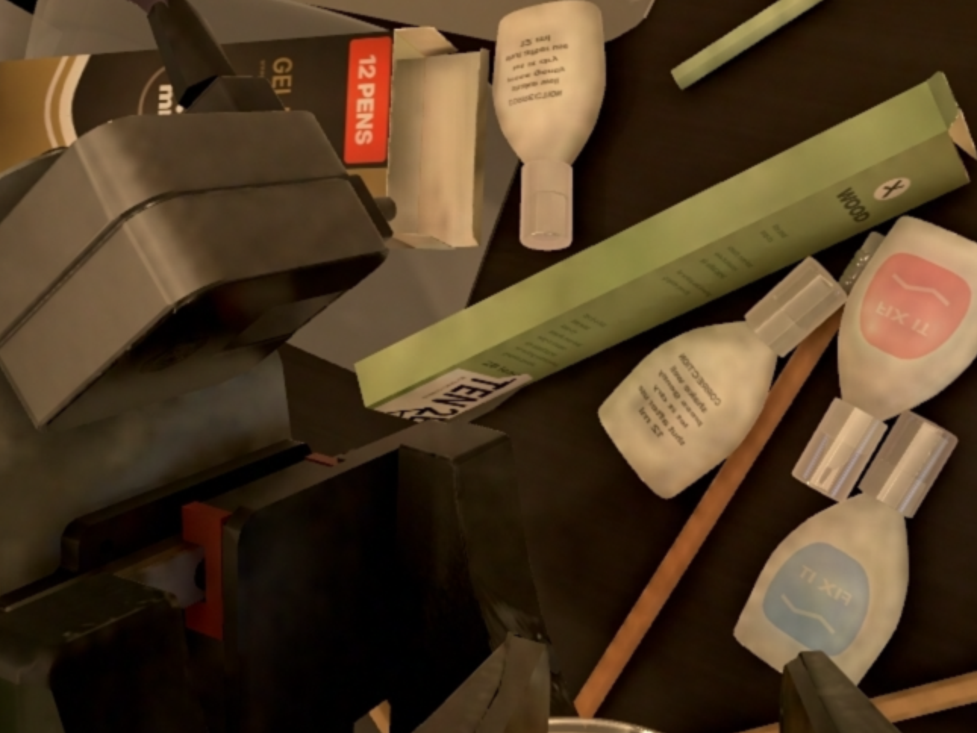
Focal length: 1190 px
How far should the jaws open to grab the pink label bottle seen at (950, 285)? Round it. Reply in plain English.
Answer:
Approximately 4 cm.
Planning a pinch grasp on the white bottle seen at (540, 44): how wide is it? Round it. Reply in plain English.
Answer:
It measures about 4 cm.
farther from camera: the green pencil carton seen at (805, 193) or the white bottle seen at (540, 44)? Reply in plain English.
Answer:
It would be the white bottle.
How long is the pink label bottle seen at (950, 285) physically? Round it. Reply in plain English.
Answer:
Roughly 5 cm at its longest.
